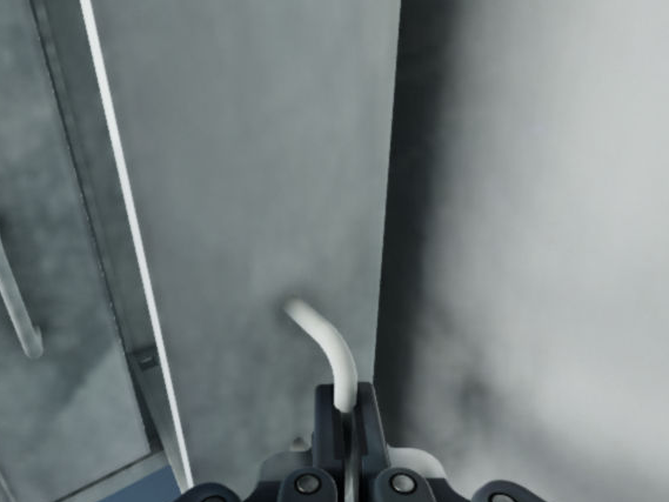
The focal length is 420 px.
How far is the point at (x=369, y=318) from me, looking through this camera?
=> Approx. 15.6 centimetres
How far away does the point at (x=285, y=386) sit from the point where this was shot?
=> Approx. 14.3 centimetres
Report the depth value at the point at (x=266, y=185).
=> Approx. 10.7 centimetres
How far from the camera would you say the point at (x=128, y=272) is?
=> Approx. 34.0 centimetres
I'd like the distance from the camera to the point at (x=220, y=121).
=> Approx. 9.3 centimetres
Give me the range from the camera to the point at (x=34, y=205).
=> Approx. 19.2 centimetres
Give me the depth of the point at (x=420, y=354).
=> Approx. 17.9 centimetres
